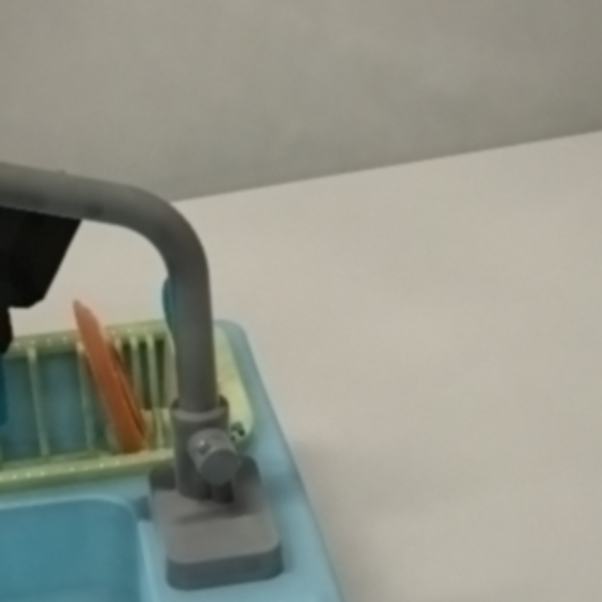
**Question:** How much distance lies between the yellow dish rack at (64, 470) and the spot at (103, 147), point to point?
**Answer:** 54.0 centimetres

**Question:** what depth is the yellow dish rack at (64, 470) at
**Answer:** 94.8 centimetres

**Question:** What's the camera depth reading for the spot at (216, 569)?
**Answer:** 86.8 centimetres

**Question:** What distance is the orange dish at (107, 372) from the camera at?
**Answer:** 97.5 centimetres

**Question:** Where along the depth axis is the spot at (200, 486), counting from the camera?
**Answer:** 90.3 centimetres

**Question:** Which of the spot at (283, 555) and the spot at (447, 330) is the camera farther from?
**Answer:** the spot at (447, 330)

**Question:** Tell me the distance between the camera and the spot at (326, 502).
**Answer:** 111.2 centimetres

